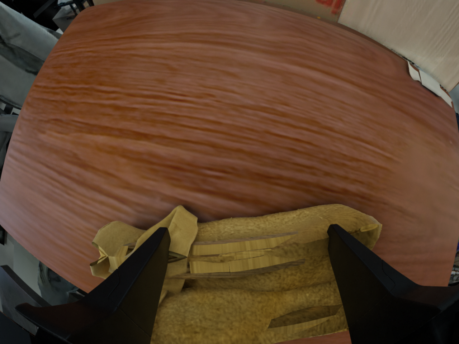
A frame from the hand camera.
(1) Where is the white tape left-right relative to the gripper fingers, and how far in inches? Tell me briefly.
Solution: Taken left-right from the claw, the white tape is located 10.2 in to the right.
